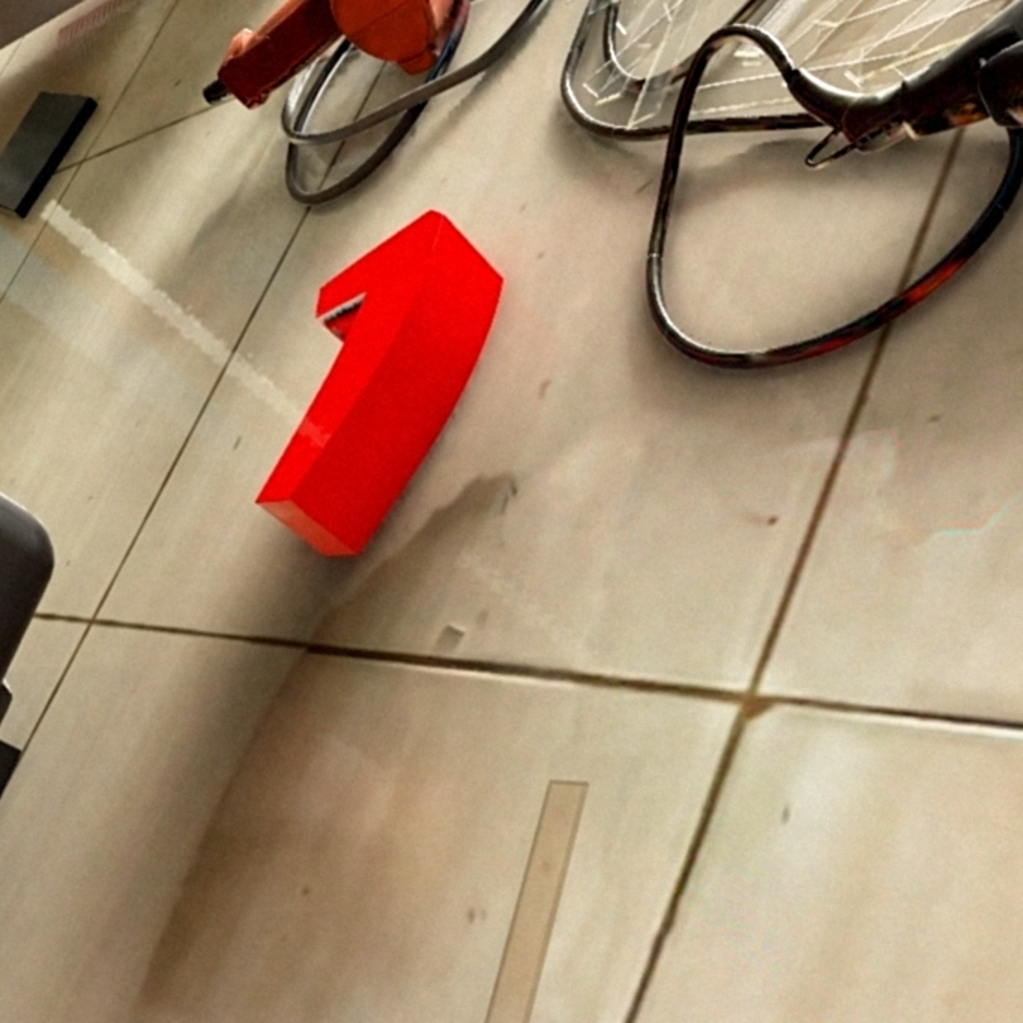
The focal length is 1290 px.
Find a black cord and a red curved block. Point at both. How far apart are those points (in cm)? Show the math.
Black cord: pixel (681, 128), depth: about 49.0 cm
Red curved block: pixel (382, 433), depth: about 51.1 cm
Gap across the image: about 16.1 cm
Depth gap = 51.1 - 49.0 = 2.1 cm
Straight-line distance = sqrt(gap across the image^2 + depth gap^2) = sqrt(16.1^2 + 2.1^2) = 16.2 cm
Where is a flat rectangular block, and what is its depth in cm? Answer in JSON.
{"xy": [57, 122], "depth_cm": 108.7}
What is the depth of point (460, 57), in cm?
67.9
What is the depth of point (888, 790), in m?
0.327
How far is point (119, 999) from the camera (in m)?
0.488
